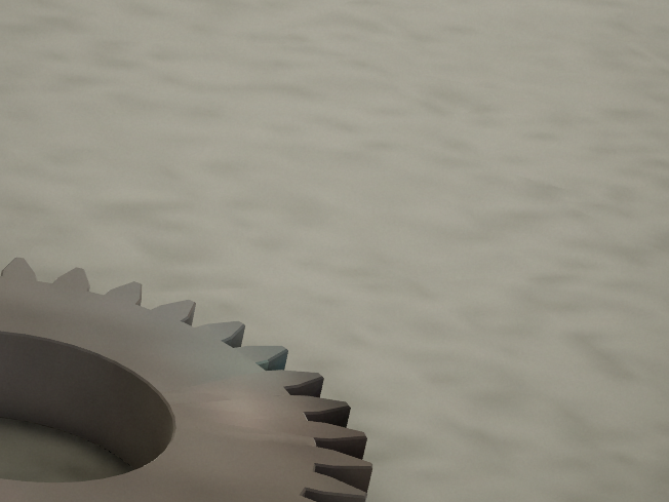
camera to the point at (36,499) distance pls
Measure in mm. The camera is 509 millimetres from the point at (36,499).
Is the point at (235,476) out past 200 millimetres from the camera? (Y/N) Y
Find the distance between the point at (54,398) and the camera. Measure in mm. Close to 576 millimetres.
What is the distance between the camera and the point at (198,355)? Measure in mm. It's roughly 577 millimetres from the lens.
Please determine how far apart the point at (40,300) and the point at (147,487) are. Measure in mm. Approximately 78 millimetres.
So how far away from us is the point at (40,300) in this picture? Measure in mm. Around 588 millimetres.
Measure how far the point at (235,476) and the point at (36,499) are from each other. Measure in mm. Close to 40 millimetres.
